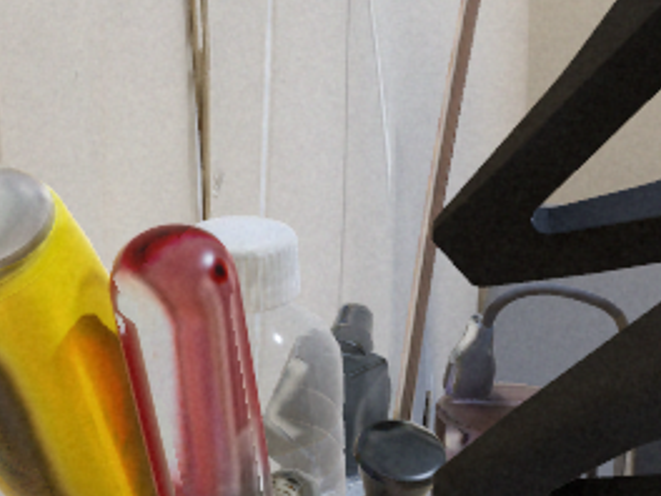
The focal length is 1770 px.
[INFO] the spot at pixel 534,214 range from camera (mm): 273
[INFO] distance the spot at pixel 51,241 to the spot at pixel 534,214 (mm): 74
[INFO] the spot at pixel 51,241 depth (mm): 265
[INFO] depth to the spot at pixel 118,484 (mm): 296
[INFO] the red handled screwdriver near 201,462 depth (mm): 284
